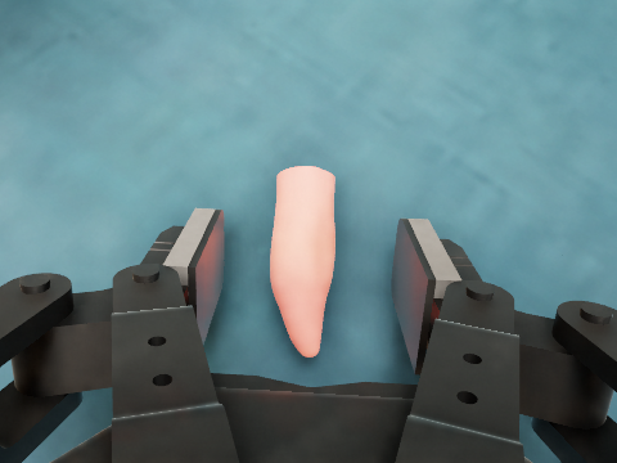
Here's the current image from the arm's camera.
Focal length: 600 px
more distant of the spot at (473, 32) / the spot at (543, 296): spot at (473, 32)
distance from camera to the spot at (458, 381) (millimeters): 78
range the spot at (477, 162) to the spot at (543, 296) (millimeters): 41
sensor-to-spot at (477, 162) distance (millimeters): 175
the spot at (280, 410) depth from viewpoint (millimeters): 79
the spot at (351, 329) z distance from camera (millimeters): 157
